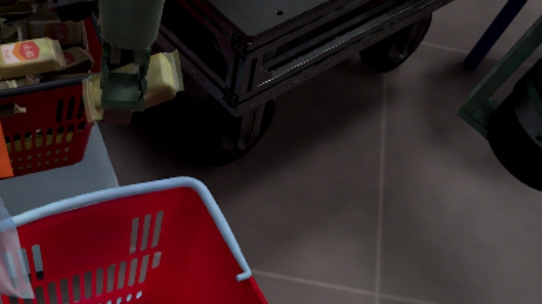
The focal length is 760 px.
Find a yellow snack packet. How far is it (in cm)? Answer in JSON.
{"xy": [33, 54], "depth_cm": 89.8}
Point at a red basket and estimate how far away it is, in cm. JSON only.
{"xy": [40, 103], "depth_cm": 88.9}
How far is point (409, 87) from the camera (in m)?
1.423
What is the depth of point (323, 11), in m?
0.951
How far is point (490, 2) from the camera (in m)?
1.628
